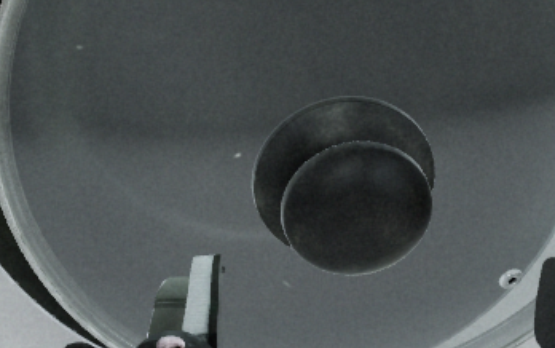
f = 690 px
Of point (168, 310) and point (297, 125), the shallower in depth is point (168, 310).
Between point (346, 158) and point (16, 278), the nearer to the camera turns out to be point (346, 158).
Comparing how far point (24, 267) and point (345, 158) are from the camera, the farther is point (24, 267).
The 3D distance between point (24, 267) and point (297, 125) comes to 15.7 centimetres.
